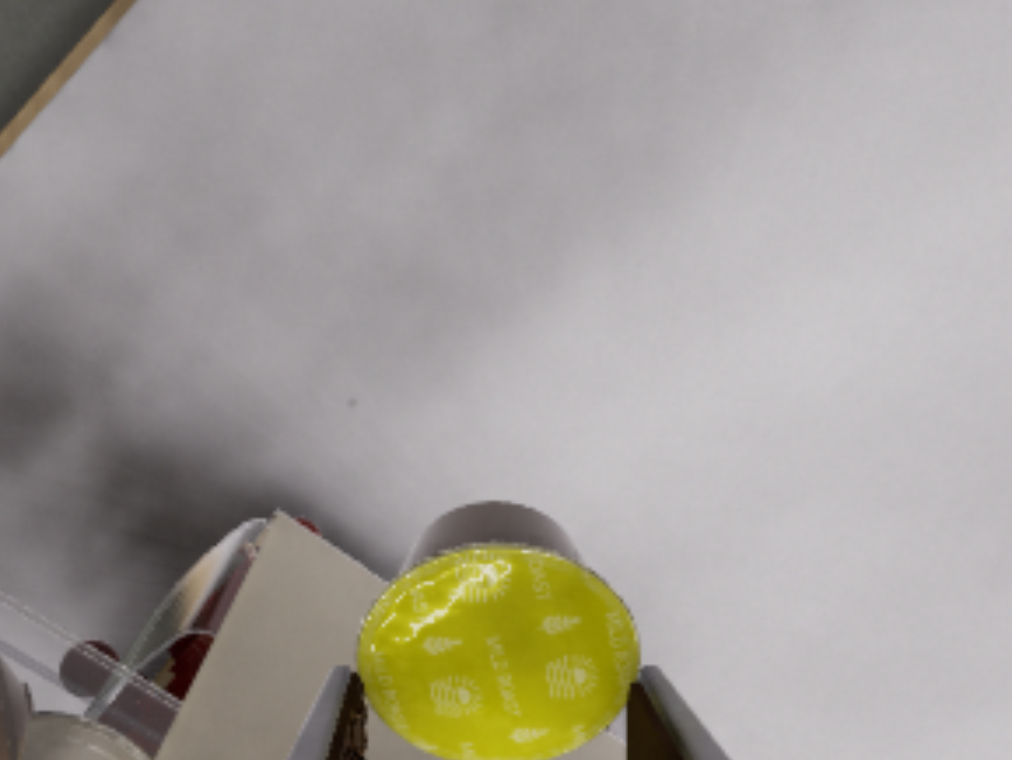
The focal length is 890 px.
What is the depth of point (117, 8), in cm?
27.0
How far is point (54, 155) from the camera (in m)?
0.27
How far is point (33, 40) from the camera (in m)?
0.52
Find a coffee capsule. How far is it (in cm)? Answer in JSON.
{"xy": [537, 635], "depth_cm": 16.1}
